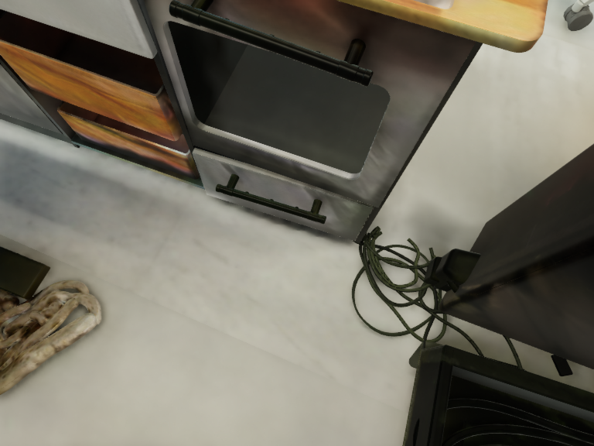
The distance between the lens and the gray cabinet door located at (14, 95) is 750 millimeters.
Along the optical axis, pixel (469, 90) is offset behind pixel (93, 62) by 290 millimeters.
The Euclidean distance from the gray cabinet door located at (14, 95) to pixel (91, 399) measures 604 millimeters.
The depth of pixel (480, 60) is 1051 millimeters.
